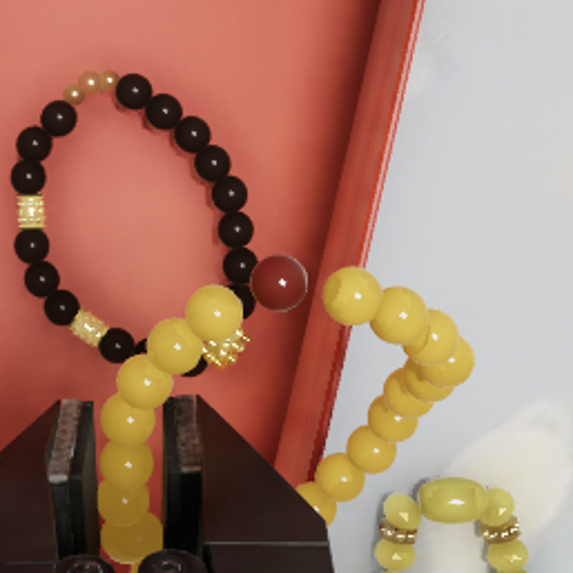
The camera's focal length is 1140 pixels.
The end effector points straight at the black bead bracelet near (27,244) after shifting 23mm to the left and 6mm up.
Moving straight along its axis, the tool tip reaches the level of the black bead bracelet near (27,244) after 83mm.
